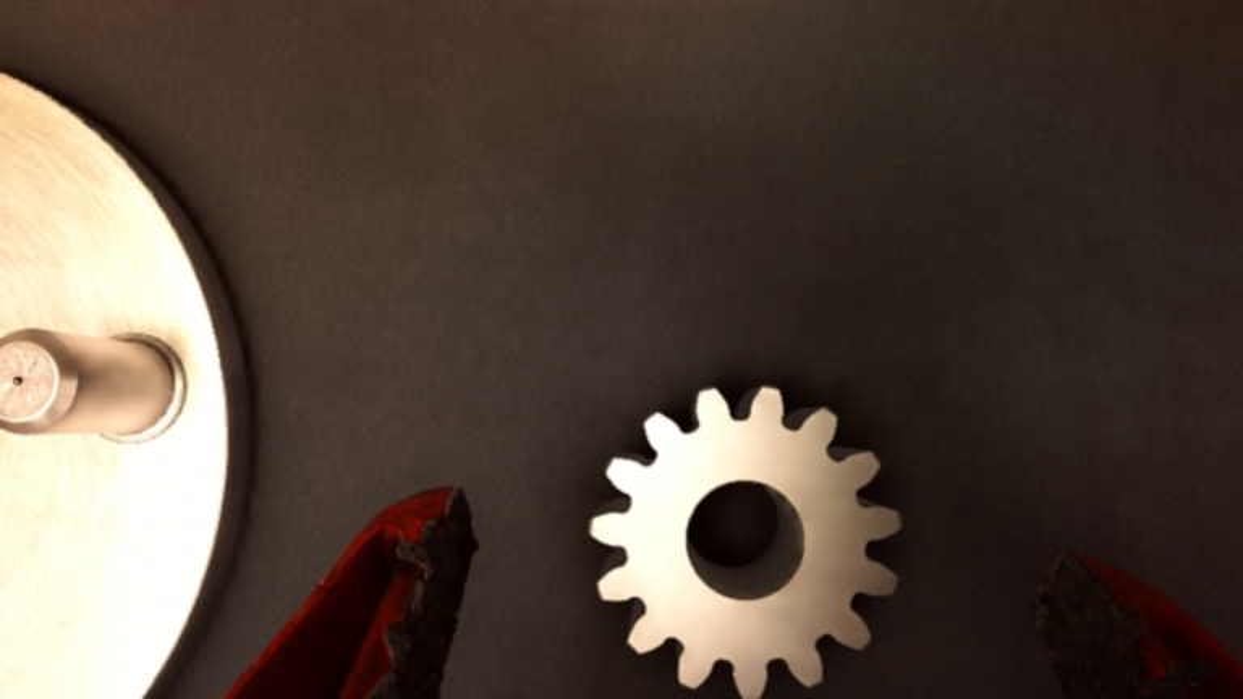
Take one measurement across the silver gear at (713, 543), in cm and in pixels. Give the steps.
Actual size ≈ 4.2 cm
Edges: (615, 549), (893, 533)
Apparent size = sqrt((893 - 615)^2 + (549 - 533)^2) = 278 px
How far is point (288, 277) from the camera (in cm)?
15.0
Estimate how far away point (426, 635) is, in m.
0.075
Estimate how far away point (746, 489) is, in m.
0.144
